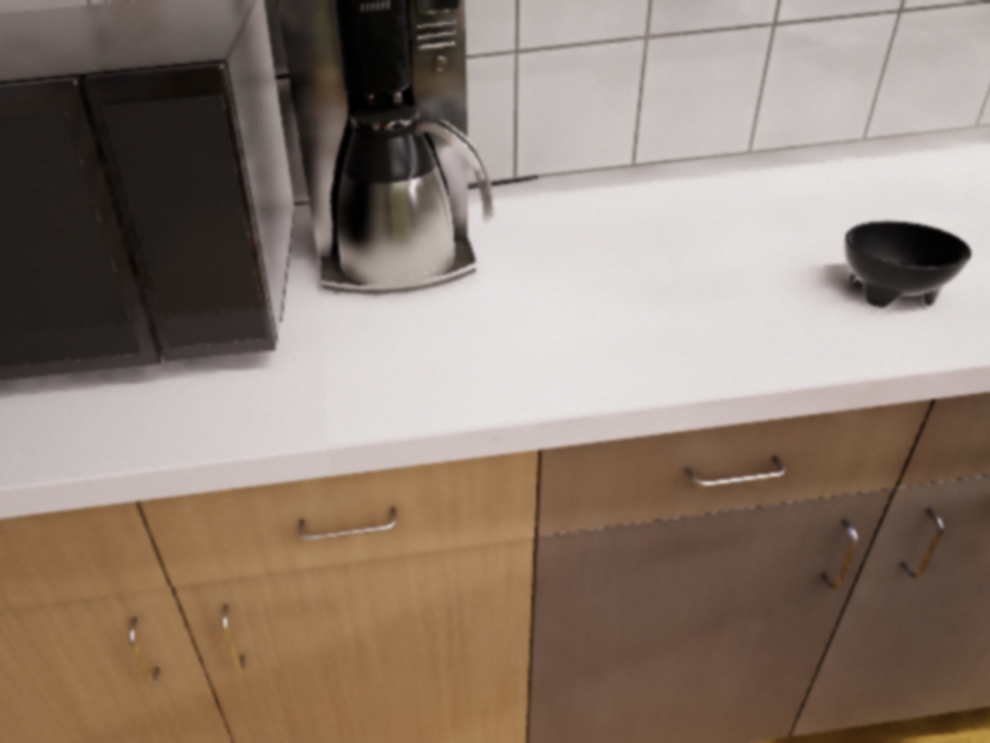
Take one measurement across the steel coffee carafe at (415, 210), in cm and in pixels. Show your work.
Actual size ~ 21.0 cm
Endpoints: (415, 108), (415, 285)
Size in pixels = 285 - 108 = 177 px
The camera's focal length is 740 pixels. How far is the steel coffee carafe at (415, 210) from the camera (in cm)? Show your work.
Depth = focal length * actual size / size in pixels = 740 * 21.0 / 177 = 87.8 cm
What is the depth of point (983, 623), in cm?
107.3
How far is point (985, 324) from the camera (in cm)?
79.9
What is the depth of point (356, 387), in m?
0.791
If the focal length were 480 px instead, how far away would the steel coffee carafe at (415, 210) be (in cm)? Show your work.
Depth = focal length * actual size / size in pixels = 480 * 21.0 / 177 = 56.9 cm
